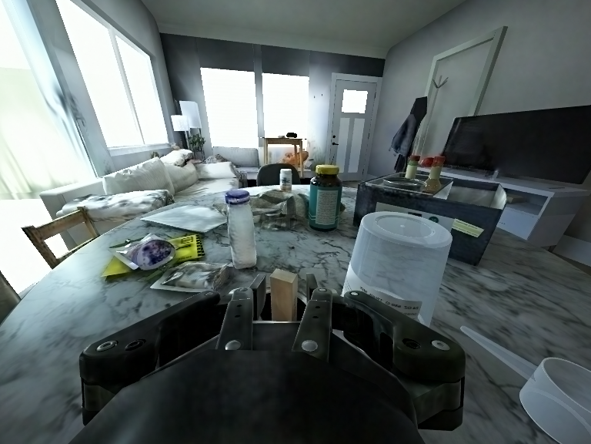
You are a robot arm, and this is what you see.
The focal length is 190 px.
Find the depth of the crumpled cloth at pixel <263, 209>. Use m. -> 0.551 m
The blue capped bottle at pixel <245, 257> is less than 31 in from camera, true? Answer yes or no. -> yes
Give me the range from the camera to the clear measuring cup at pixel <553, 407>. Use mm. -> 153 mm
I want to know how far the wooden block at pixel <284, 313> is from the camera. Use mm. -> 204 mm
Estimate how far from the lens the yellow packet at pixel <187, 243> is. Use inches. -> 16.7 in
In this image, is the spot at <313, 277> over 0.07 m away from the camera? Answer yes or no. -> yes
